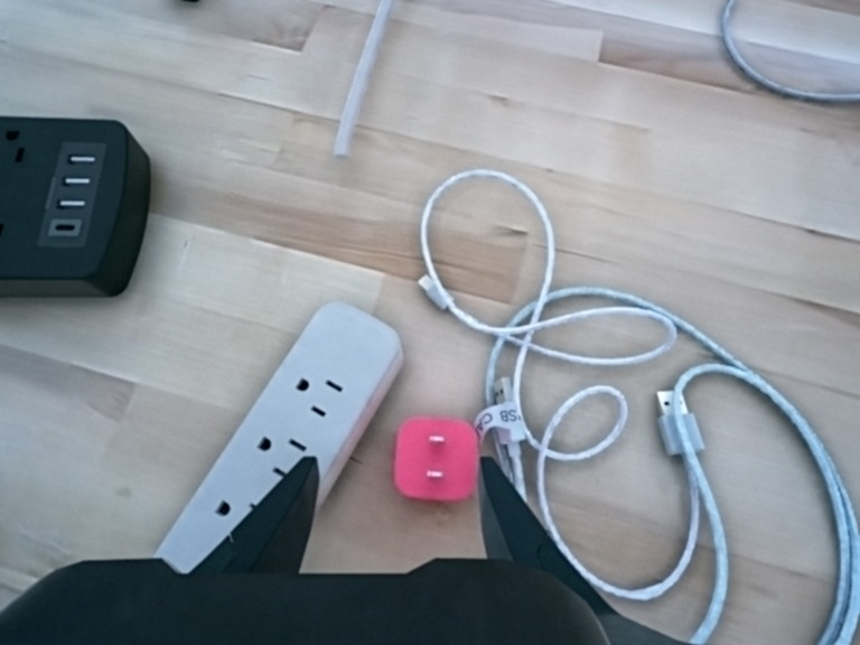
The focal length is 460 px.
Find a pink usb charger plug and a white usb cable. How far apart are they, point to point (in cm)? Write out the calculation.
Pink usb charger plug: at (450, 445), depth ~ 18.9 cm
White usb cable: at (430, 287), depth ~ 24.4 cm
Difference in the image plane ~ 7.0 cm
Depth difference = 24.4 - 18.9 = 5.5 cm
Total distance = sqrt(difference in the image plane**2 + depth difference**2) = sqrt(7.0**2 + 5.5**2) = 8.9 cm
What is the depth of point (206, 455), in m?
0.223
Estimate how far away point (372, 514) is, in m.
0.215
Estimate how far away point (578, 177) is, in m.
0.276
